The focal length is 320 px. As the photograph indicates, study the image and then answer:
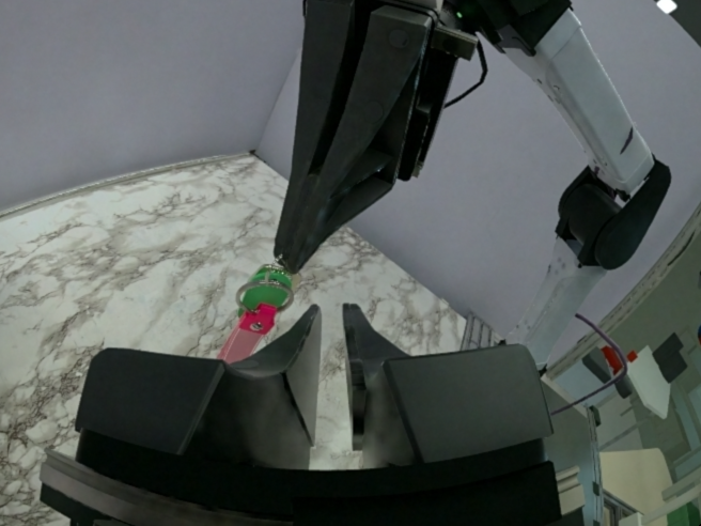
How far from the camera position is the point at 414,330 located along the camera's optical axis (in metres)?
0.602

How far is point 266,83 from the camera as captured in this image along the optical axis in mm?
693

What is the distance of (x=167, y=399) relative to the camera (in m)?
0.032

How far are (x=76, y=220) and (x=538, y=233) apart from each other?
90.8cm

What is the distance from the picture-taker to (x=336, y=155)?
0.125m

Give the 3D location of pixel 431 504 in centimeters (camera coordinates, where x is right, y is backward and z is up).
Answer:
(0.8, -2.5, -2.5)

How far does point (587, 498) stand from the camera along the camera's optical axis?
43.4cm

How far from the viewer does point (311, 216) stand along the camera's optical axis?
0.133 metres

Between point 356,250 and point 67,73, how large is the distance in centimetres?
66.9

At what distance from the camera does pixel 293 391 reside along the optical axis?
0.240 ft

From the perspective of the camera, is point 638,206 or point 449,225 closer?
point 638,206

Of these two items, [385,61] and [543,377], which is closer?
[385,61]

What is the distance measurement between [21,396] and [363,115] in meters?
0.412

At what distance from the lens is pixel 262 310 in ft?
0.518

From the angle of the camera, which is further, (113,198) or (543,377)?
(543,377)

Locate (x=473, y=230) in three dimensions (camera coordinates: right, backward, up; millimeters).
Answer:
(289, -696, 74)

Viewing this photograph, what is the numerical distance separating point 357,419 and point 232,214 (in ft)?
1.862

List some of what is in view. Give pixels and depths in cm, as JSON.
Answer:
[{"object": "pink keyring", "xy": [250, 325], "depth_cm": 16.5}]
